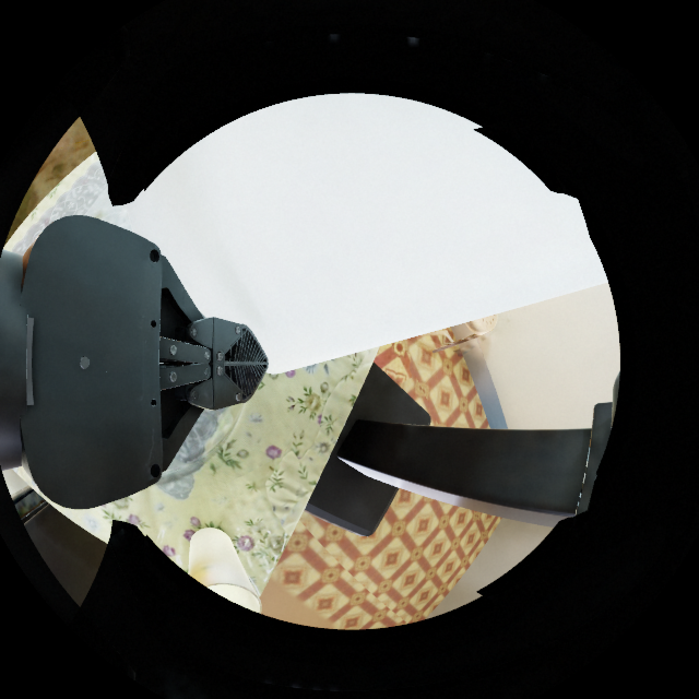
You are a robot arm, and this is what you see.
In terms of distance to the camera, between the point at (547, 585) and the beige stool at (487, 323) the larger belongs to the beige stool at (487, 323).
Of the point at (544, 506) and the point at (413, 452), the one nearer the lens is the point at (544, 506).
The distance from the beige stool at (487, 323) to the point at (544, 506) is 99 cm.
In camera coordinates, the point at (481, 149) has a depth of 5 cm.
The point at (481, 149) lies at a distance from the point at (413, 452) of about 63 cm.
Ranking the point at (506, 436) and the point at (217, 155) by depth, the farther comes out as the point at (506, 436).
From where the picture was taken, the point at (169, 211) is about 15 cm away.
